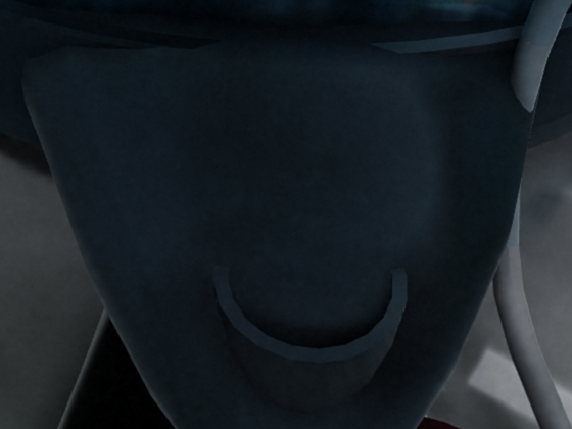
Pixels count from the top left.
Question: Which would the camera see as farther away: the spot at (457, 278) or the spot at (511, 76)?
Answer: The spot at (511, 76)

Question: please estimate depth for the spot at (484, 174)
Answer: 17.4 cm

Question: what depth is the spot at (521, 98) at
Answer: 19.2 cm

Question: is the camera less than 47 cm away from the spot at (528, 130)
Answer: Yes

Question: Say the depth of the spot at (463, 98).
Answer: 18.4 cm

